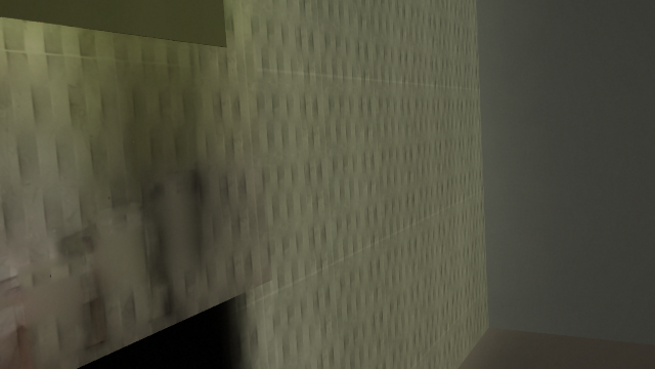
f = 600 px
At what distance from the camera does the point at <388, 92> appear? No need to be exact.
about 7 ft
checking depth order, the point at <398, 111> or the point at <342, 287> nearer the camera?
the point at <342, 287>
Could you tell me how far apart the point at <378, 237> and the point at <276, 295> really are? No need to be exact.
about 2 ft
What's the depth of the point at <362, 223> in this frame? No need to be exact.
about 7 ft
